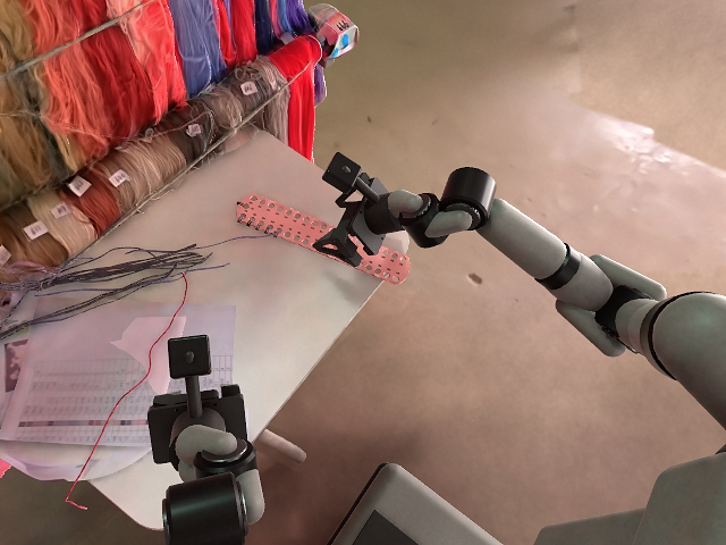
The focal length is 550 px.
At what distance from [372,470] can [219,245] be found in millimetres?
1022

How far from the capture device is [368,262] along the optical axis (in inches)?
34.92

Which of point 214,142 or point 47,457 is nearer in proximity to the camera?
point 47,457

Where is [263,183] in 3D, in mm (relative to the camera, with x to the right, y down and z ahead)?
(-170, -152, 933)

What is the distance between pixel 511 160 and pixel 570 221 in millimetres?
363

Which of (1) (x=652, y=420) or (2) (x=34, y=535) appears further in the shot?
(1) (x=652, y=420)

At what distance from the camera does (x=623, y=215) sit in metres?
2.30

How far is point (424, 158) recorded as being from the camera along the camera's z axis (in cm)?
226.3

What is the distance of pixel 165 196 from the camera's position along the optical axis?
0.89 meters

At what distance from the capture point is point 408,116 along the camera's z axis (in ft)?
7.76

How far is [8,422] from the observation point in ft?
2.20

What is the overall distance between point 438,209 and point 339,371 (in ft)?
3.77

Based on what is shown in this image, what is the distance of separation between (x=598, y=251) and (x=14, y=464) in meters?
2.07

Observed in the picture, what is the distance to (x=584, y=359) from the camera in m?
1.93

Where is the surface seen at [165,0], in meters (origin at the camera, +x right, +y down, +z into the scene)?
(-0.263, -0.362, 0.726)

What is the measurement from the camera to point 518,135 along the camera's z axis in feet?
7.95

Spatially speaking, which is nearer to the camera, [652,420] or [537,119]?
[652,420]
